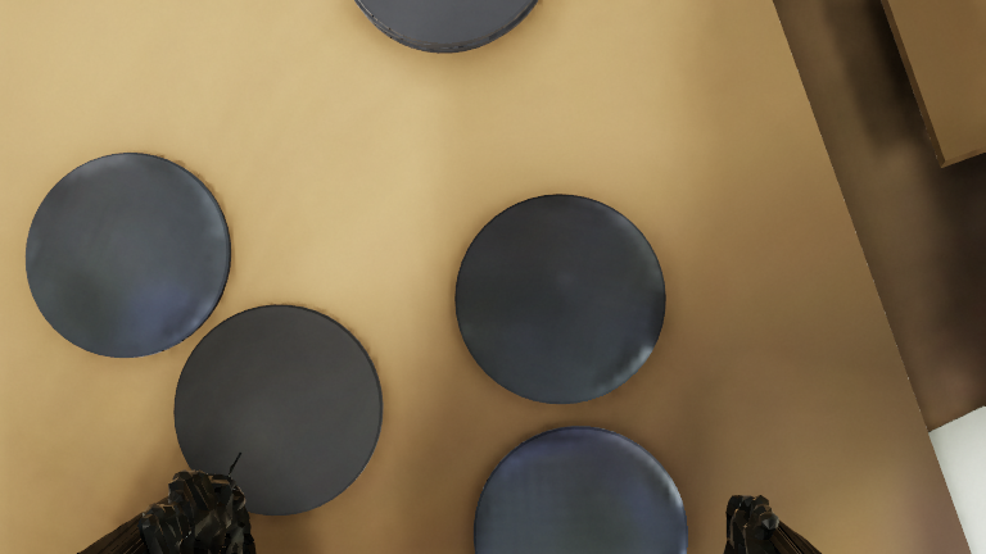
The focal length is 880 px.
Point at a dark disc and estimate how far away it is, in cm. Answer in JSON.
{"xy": [158, 244], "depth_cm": 17.2}
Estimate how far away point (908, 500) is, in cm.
16.6
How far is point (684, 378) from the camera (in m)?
0.169
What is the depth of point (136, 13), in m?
0.177
